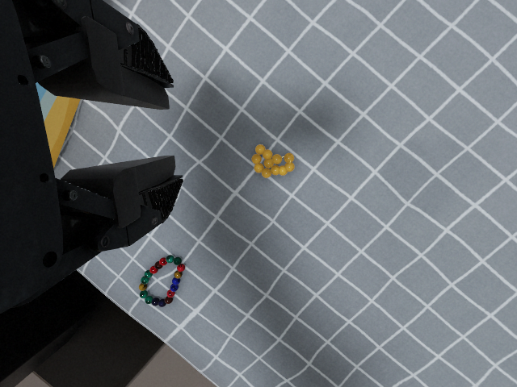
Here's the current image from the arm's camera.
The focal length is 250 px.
<question>how to center the jaws on the yellow bead bracelet at (260,148)? left or right, up or down, how much
In centimeters, please. Round it. Say it as you would aloud.</question>
<answer>Right by six centimetres and down by two centimetres.</answer>
<question>lateral offset of the multicolour bead bracelet at (148,301) from the gripper fingers? In centimeters, please. Round it. Say it as you would aloud.</question>
<answer>Left by eight centimetres.</answer>
<question>20 centimetres forward along the gripper axis — would that still leave it short of pixel (49,127)? Reply YES or NO.</question>
<answer>NO.</answer>
<question>What does the arm have to do, in the gripper's frame, to bring its fingertips to pixel (159,268)? In centimeters, please. Round it. Say it as you would aloud.</question>
<answer>Left by six centimetres, down by sixteen centimetres and forward by eight centimetres.</answer>
<question>how much to nudge the hand left or right for pixel (49,127)
In centimeters, please. Round it. Say it as you would aloud.</question>
<answer>Left by seventeen centimetres.</answer>
<question>How far should the fingers shift up or down, in the wrist frame, to be in line with the multicolour bead bracelet at (148,301)? In centimeters, please. Round it. Say it as you would aloud.</question>
<answer>Down by twenty-one centimetres.</answer>
<question>Point the gripper at pixel (179,276): going by the camera picture, up or down?</question>
<answer>Down.</answer>
